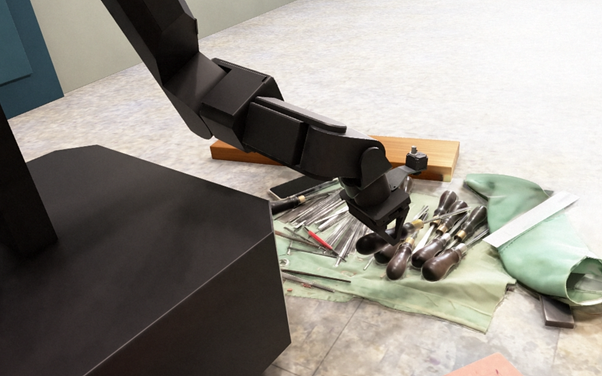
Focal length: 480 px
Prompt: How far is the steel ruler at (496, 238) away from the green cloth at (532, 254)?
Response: 80 millimetres

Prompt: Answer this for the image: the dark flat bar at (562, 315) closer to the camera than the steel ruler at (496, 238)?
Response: Yep

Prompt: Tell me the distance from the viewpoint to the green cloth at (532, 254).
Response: 862 millimetres

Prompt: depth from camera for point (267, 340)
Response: 688 millimetres

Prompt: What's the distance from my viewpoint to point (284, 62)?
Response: 2426 millimetres

